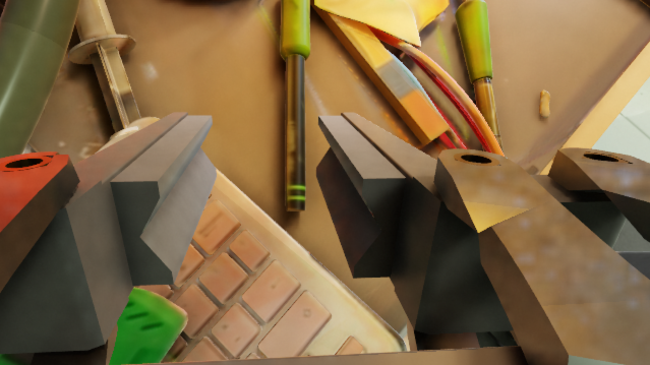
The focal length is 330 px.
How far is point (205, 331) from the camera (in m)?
0.12
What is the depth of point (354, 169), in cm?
6.2
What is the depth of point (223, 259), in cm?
12.9
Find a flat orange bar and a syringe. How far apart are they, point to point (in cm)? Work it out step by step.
Flat orange bar: at (394, 84), depth ~ 15.6 cm
Syringe: at (94, 8), depth ~ 14.5 cm
Gap across the image ~ 13.9 cm
Depth gap = 15.6 - 14.5 = 1.1 cm
Distance = sqrt(gap across the image**2 + depth gap**2) = sqrt(13.9**2 + 1.1**2) = 13.9 cm
